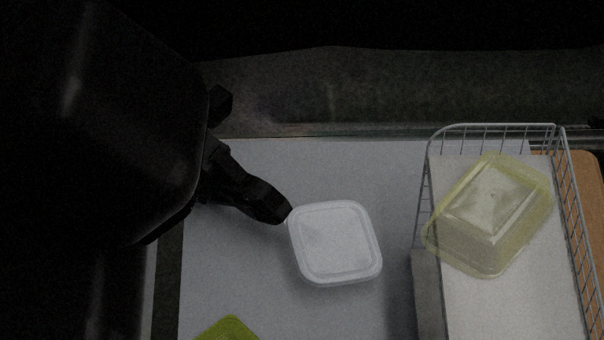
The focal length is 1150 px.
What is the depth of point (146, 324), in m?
0.942
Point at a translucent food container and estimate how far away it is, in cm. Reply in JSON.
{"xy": [517, 203], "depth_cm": 128.8}
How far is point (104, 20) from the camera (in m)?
0.812
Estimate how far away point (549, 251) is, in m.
1.301
